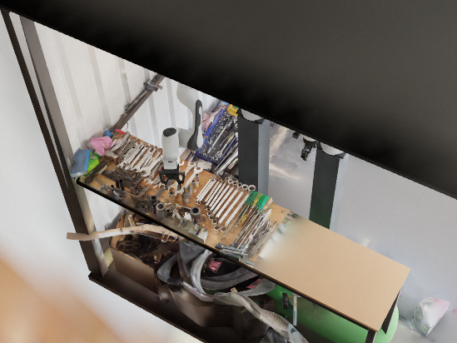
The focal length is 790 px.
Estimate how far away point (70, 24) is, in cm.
314.6
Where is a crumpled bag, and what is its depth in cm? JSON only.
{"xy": [424, 315], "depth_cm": 466.0}
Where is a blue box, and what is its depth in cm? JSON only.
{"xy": [85, 155], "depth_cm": 425.5}
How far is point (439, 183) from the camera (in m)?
2.585
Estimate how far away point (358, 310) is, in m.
3.717
